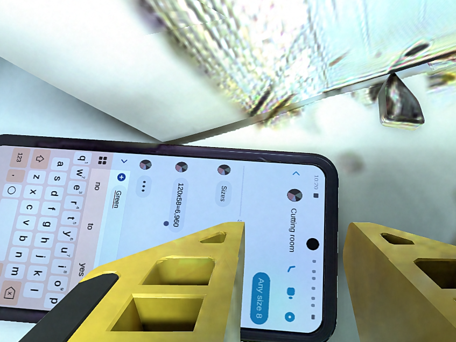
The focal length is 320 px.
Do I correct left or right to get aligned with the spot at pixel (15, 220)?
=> Hmm, left.
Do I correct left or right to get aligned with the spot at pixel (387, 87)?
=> Hmm, right.
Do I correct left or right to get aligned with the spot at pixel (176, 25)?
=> Hmm, left.
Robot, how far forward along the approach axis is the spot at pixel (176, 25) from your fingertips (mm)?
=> That'd be 24 mm.
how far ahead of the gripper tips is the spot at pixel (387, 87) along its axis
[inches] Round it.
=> That'd be 3 in.
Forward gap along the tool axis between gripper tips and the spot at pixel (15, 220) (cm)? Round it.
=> Close to 4 cm.
